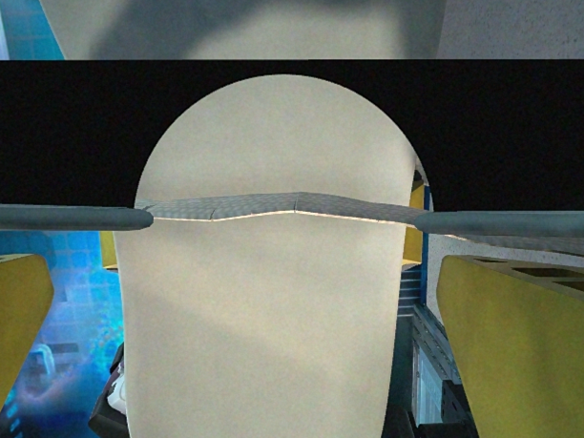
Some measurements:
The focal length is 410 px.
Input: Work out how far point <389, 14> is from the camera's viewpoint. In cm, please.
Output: 9.9
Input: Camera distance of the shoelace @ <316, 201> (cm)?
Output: 7.9
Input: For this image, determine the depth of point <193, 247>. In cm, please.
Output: 11.1
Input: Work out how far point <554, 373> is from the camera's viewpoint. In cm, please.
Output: 6.3
